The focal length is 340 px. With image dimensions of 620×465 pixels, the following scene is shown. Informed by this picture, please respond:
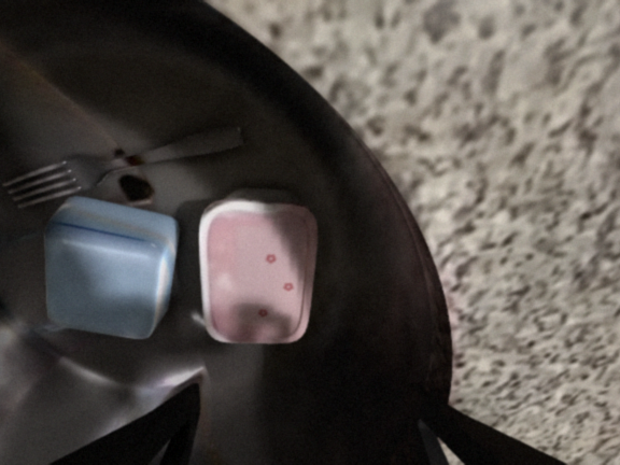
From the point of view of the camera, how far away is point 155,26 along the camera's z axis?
18.8cm

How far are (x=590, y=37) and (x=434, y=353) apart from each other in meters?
0.124

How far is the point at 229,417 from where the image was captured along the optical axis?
317 mm

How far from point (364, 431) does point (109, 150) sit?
255 millimetres

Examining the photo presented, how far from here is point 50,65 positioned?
20.3 cm

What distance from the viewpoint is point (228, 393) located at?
32.9 cm

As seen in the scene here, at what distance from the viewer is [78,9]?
0.174 m

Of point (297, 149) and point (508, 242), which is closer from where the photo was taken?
point (508, 242)

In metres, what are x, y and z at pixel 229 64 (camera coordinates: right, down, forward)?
(-0.048, -0.101, 0.205)

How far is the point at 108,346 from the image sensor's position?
30.4cm

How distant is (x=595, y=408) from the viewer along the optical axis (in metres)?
0.156

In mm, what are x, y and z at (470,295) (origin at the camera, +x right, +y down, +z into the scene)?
(56, 22, 122)

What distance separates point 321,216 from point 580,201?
174 mm

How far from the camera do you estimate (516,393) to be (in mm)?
147

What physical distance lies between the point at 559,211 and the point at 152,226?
0.743 ft

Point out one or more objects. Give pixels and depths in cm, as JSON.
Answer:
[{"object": "steel fork", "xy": [86, 179], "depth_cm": 23.5}, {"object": "blue lunch box", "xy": [96, 244], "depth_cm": 22.1}]

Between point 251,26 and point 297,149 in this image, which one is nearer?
point 251,26

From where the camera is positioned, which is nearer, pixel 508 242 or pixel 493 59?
pixel 493 59
